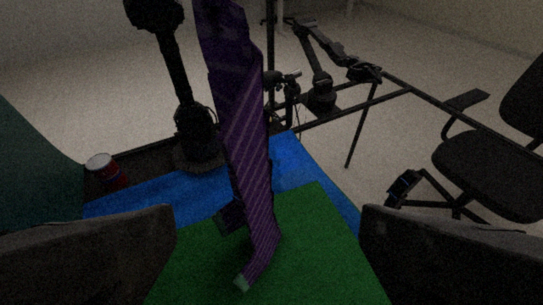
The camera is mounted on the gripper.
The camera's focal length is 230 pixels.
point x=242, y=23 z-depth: 0.153 m
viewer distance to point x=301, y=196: 0.592 m
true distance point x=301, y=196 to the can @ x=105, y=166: 0.559 m
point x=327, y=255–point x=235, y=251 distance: 0.200 m
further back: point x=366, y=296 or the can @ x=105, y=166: the can @ x=105, y=166
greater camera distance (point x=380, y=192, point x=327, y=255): point x=380, y=192
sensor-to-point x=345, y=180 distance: 1.631 m
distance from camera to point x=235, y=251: 0.497 m
